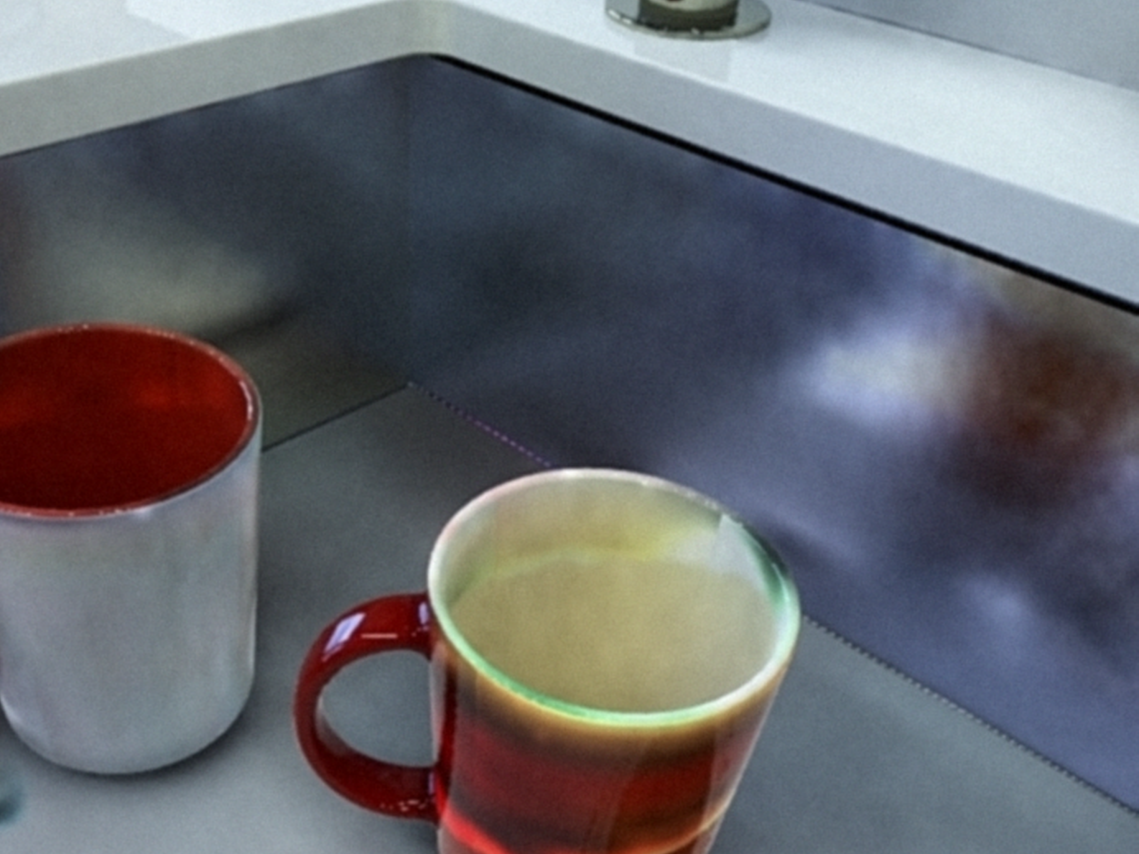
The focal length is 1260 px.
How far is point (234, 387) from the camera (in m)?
0.349
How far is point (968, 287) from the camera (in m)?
0.339
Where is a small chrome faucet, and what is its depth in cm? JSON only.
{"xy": [693, 2], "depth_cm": 40.9}
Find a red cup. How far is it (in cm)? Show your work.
Location: (655, 688)
Opposite edges: (438, 842), (731, 510)
Span in pixels = √((731 - 438)² + (842 - 510)²) = 443 px
True span ≈ 11.6 cm
Depth = focal length × true span / span in pixels = 1260 × 11.6 / 443 = 33.0 cm
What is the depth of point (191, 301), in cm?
43.9
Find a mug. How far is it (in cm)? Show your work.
Location: (153, 431)
Opposite edges: (61, 765), (71, 324)
Span in pixels = √((71 - 61)² + (765 - 324)²) = 441 px
True span ≈ 12.5 cm
Depth = focal length × true span / span in pixels = 1260 × 12.5 / 441 = 35.7 cm
